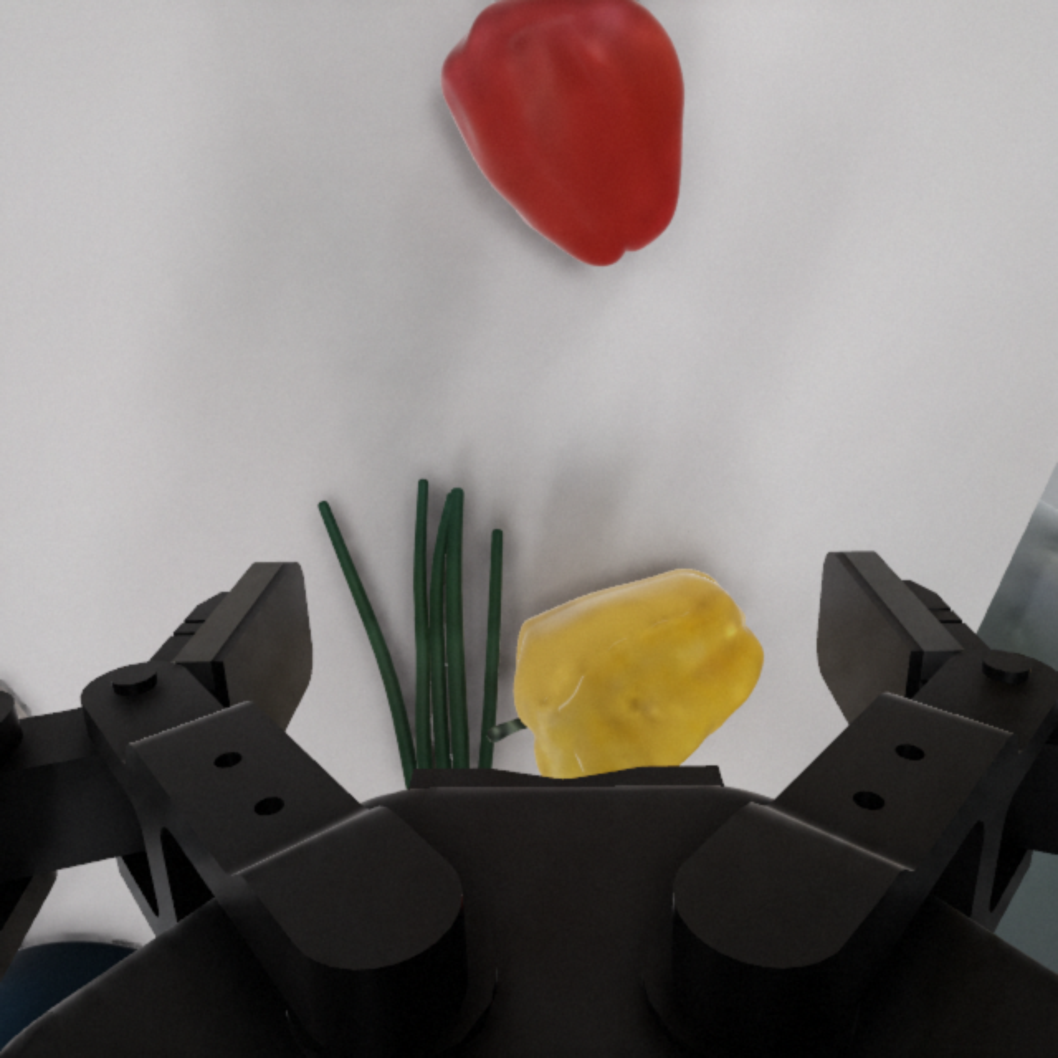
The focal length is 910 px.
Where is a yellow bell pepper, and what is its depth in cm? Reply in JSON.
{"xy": [624, 653], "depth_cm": 30.3}
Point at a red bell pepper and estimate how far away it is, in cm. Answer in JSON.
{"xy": [567, 66], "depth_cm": 24.1}
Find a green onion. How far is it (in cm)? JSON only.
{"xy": [457, 698], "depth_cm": 36.1}
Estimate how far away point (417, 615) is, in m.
0.348
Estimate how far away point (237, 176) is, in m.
0.308
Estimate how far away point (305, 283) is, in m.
0.320
